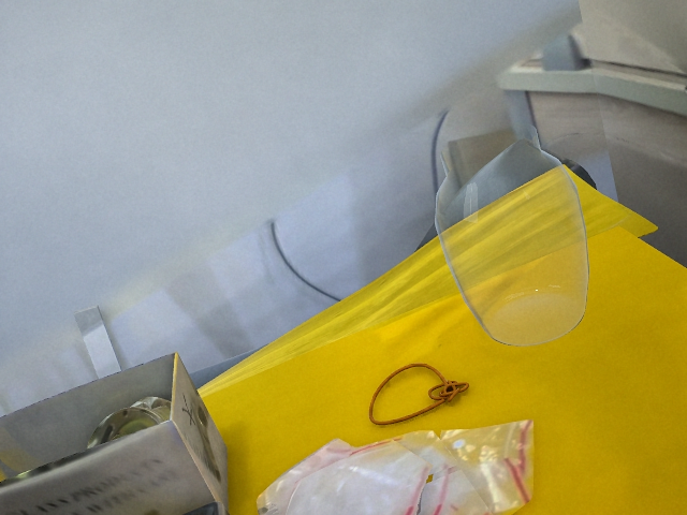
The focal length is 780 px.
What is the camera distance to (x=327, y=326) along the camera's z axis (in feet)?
3.005

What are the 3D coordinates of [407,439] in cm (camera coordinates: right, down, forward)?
(4.9, 14.1, 60.3)

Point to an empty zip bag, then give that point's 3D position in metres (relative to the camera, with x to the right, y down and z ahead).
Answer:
[496, 473], at (0.106, 0.151, 0.543)

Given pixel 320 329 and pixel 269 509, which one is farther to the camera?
pixel 320 329

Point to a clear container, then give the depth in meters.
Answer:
(538, 256), 0.607 meters

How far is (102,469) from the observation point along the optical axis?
55.8 centimetres

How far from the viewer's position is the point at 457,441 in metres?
0.586

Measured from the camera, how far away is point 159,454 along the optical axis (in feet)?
1.834

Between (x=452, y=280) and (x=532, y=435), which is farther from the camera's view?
(x=452, y=280)

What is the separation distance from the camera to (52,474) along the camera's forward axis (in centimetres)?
55.4

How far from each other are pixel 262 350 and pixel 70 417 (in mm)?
319

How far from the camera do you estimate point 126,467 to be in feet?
1.837

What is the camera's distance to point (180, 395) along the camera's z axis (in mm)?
599

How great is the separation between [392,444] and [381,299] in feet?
1.114

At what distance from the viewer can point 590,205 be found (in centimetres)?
90.3

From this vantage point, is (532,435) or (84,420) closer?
(532,435)

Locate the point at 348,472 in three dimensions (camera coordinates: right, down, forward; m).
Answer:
(0.004, 0.160, 0.580)

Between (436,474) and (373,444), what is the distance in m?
0.067

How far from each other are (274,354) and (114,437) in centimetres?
28.7
